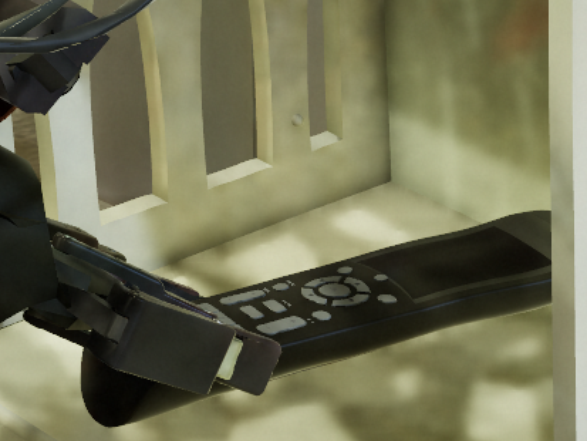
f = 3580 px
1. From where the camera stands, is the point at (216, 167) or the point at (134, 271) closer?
the point at (134, 271)
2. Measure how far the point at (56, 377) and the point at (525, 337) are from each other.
0.20 metres
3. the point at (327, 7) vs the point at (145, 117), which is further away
the point at (145, 117)
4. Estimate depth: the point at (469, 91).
1.57 metres
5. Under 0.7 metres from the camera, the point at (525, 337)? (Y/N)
N
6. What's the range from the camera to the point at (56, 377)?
1.48 metres
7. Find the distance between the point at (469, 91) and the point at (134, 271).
0.29 metres
